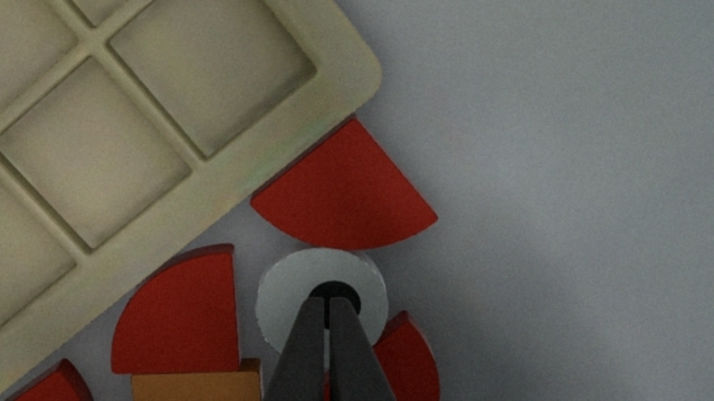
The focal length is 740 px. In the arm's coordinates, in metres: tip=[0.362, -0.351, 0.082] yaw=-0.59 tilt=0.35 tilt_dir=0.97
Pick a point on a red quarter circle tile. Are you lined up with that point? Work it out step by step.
Red quarter circle tile: pixel (193, 309)
Spot straight below the gripper: (325, 301)
Error right in the picture ~ -0.024 m
Error up in the picture ~ -0.002 m
Picture right, in the arm's axes = (cos(yaw), sin(yaw)) = (cos(-0.59), sin(-0.59)) = (0.831, -0.556)
Picture up, in the arm's axes = (-sin(yaw), cos(yaw)) = (0.556, 0.831)
Move = error right * picture right + error up * picture up = -0.024 * (0.831, -0.556) + (-0.002) * (0.556, 0.831) = (-0.021, 0.012) m
Goal = tip + move = (0.362, -0.351) + (-0.021, 0.012) = (0.341, -0.339) m
Distance to move = sqrt((-0.021)**2 + 0.012**2) = 0.024 m
Lined up (within 0.02 m)? 0.024 >= 0.02, so no
